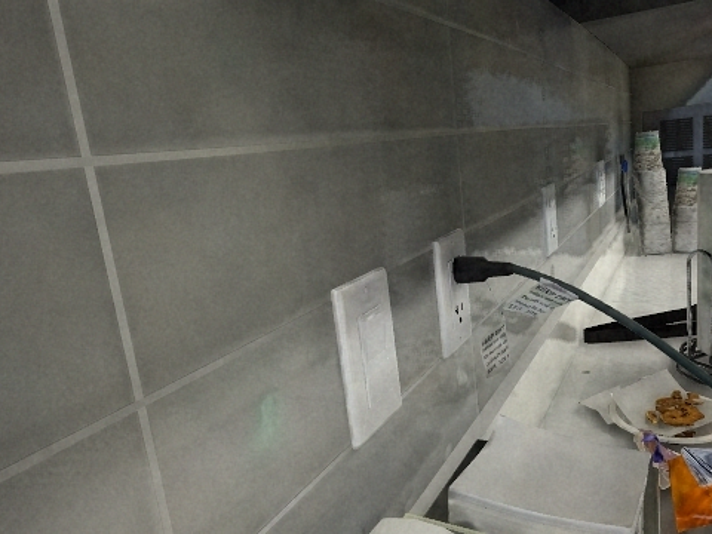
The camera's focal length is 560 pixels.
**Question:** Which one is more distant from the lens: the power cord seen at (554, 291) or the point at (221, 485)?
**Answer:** the power cord seen at (554, 291)

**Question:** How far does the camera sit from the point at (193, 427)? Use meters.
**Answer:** 0.269 meters

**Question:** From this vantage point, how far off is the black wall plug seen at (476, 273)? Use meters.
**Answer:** 0.514 meters

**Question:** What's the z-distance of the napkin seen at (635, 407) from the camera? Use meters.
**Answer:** 0.747 meters

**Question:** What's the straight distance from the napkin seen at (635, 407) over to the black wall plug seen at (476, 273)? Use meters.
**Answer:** 0.404 meters

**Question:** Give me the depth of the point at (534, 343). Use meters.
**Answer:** 0.801 meters

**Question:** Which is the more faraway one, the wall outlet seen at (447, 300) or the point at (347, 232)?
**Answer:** the wall outlet seen at (447, 300)

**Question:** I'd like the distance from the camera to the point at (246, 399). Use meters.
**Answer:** 0.300 meters

